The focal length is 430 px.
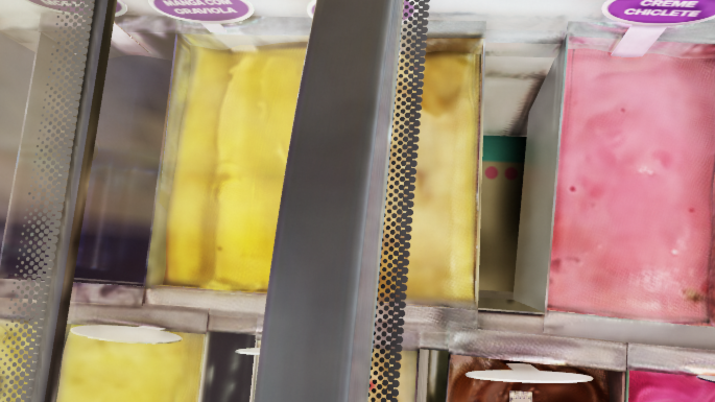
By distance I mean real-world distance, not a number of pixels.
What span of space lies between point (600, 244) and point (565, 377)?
0.343ft

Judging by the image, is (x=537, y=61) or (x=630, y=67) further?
(x=537, y=61)

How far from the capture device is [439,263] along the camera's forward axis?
308mm

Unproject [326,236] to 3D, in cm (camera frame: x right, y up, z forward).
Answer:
(-1.0, -1.3, 15.7)

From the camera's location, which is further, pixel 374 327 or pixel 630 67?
pixel 630 67

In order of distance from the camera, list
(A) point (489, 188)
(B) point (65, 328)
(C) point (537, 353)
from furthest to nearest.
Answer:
(A) point (489, 188) > (C) point (537, 353) > (B) point (65, 328)

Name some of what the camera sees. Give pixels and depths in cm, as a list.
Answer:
- pink gelato tub (666, 102): 29.3 cm

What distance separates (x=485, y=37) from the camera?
0.320 metres

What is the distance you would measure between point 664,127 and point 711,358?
16.3cm

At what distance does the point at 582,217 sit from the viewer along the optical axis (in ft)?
0.953

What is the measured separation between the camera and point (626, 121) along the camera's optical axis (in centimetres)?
29.6

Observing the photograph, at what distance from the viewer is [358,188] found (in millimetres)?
160

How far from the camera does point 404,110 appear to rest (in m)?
0.195

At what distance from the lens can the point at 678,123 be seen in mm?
289

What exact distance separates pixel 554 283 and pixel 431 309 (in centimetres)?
9.1

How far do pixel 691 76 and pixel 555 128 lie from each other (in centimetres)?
11.3

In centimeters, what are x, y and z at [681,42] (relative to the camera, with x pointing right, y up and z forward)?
(23.0, 11.3, 28.7)

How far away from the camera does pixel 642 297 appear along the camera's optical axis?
0.271m
